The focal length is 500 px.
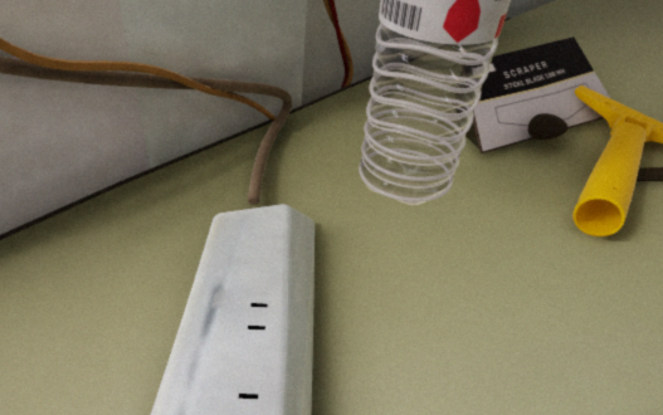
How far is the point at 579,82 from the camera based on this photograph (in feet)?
1.573

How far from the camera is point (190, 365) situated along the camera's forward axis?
184 millimetres

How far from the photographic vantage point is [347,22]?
1.562 ft

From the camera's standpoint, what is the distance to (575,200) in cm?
35.8

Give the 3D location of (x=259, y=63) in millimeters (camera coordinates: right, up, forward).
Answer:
(-57, 107, 400)

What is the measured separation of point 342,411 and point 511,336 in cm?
9.9

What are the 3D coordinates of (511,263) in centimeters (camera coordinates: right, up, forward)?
(10.4, -3.5, 29.7)

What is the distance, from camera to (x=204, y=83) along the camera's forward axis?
327 millimetres

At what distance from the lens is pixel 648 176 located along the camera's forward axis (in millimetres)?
389

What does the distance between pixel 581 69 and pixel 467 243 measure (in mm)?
275

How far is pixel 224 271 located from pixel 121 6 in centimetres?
17.1

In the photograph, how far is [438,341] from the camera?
0.799ft

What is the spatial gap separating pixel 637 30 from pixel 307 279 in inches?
25.58

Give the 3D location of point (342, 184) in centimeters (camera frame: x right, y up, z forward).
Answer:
(0.6, 1.3, 35.0)

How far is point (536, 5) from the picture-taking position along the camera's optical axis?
32.82 inches

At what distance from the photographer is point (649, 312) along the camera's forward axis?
0.900 ft
